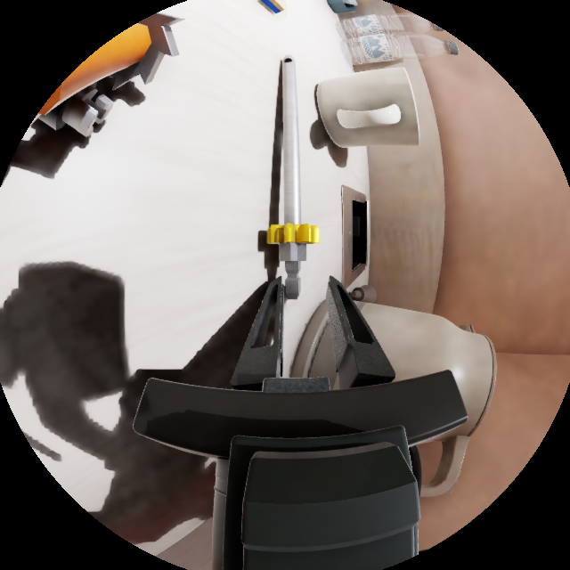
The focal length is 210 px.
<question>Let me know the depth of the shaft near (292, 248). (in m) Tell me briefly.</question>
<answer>0.110 m from the camera.</answer>
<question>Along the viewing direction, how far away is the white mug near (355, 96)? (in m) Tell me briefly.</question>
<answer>About 0.122 m from the camera.</answer>
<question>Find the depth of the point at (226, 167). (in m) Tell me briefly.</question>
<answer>Around 0.087 m.</answer>
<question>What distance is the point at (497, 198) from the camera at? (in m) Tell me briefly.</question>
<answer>Roughly 0.216 m from the viewpoint.</answer>
